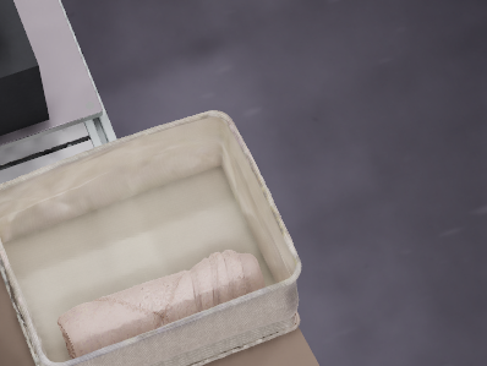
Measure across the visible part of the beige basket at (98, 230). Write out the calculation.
Real span ≈ 29.6 cm
Opposite edges: (13, 307), (276, 207)
Apparent span = √((276 − 13)² + (307 − 207)²) = 281 px
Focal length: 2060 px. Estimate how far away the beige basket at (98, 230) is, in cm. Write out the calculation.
Distance = focal length × real span ÷ apparent span = 2060 × 29.6 ÷ 281 = 217.0 cm
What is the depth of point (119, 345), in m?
2.084
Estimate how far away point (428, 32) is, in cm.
343.5
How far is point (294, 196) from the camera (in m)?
3.313
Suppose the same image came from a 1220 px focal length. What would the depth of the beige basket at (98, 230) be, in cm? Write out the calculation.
Distance = focal length × real span ÷ apparent span = 1220 × 29.6 ÷ 281 = 128.5 cm
